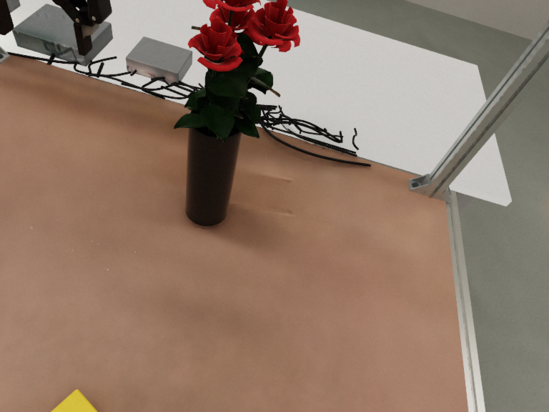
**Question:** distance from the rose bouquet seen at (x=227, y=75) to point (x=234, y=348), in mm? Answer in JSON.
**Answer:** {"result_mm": 443}

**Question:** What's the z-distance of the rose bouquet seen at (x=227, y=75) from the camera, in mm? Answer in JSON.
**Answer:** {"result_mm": 520}

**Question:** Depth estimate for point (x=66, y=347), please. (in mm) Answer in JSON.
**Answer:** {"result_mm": 615}

